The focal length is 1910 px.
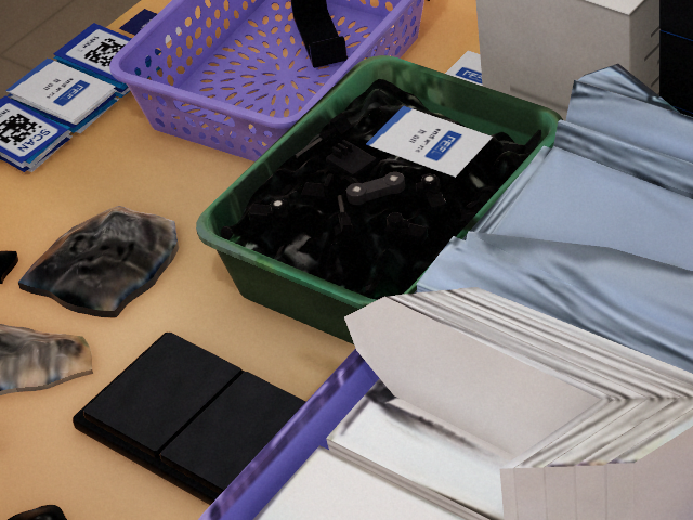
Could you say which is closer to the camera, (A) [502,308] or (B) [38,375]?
(A) [502,308]

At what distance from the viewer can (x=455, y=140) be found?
1391 mm

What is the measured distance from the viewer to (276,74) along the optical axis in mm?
1577

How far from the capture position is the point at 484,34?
143.9 cm

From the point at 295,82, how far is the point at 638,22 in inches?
13.03

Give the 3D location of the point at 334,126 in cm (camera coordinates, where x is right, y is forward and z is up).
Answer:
(-0.9, 140.3, 9.8)

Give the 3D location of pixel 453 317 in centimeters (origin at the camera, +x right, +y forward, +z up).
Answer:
(6.4, 115.2, -3.5)

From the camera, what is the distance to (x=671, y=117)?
1263 millimetres

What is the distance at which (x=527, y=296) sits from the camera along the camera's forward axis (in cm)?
118.6

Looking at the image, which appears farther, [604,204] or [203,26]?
[203,26]

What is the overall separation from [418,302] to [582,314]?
100 millimetres

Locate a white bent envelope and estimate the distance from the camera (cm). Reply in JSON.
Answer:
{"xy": [470, 393], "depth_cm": 117.2}

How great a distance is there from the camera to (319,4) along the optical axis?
161.9 cm

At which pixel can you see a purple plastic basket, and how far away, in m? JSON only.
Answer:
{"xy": [407, 17], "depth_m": 1.553}

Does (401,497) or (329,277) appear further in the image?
(329,277)

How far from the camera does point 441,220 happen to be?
133.5 centimetres

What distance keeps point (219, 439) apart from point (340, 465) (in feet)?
0.35

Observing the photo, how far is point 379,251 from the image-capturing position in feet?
4.33

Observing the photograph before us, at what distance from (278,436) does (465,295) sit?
0.15 m
